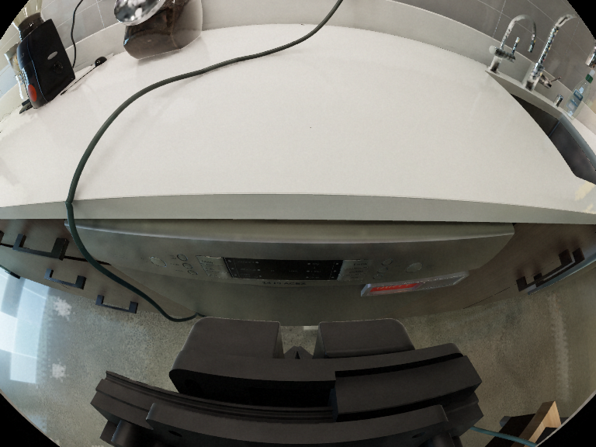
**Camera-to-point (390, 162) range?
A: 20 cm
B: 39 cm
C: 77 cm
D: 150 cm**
A

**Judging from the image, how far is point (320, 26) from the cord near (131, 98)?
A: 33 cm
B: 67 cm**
A

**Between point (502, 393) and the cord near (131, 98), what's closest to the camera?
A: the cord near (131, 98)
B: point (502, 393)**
A

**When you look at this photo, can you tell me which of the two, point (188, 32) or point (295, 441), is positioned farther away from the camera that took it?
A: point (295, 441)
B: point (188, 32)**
B

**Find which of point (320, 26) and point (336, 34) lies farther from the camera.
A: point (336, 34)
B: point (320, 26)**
A

